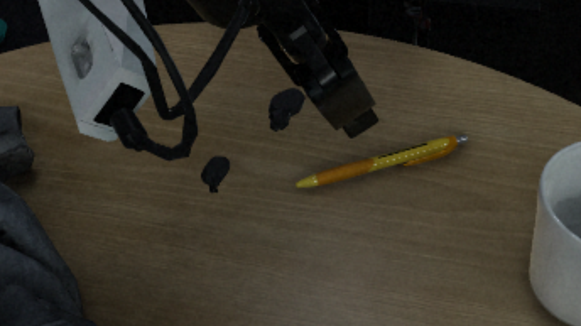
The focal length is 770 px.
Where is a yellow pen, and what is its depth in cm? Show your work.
Location: (369, 164)
Opposite edges: (296, 187), (467, 140)
Size in the image = √((467 - 296)² + (187 - 140)²) = 177 px
True size ≈ 13.8 cm
Distance = focal length × true size / size in the image = 770 × 13.8 / 177 = 60.0 cm
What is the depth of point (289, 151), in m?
0.604
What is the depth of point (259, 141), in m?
0.614
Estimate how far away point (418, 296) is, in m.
0.508
